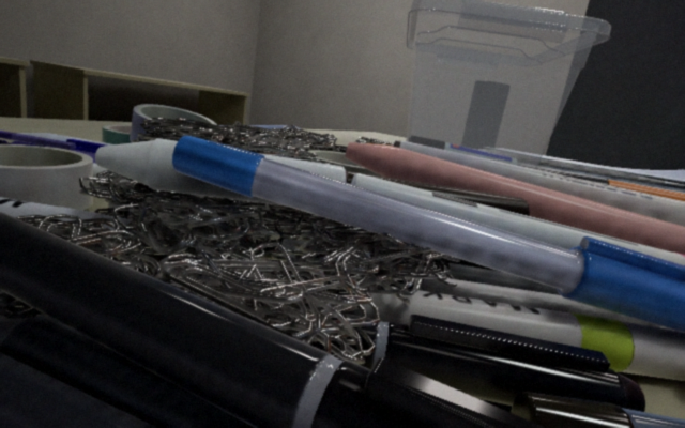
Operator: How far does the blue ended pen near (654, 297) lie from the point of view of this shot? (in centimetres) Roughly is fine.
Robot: Around 9 cm.
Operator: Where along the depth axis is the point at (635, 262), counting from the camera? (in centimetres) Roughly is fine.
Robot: Around 9 cm.
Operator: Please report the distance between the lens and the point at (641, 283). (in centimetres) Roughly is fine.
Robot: Around 9 cm.
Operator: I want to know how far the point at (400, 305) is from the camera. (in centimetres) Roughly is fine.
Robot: Around 10 cm.
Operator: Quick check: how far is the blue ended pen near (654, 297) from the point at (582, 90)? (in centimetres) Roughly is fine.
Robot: Around 192 cm.
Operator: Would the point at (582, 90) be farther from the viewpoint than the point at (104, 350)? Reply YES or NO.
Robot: YES.
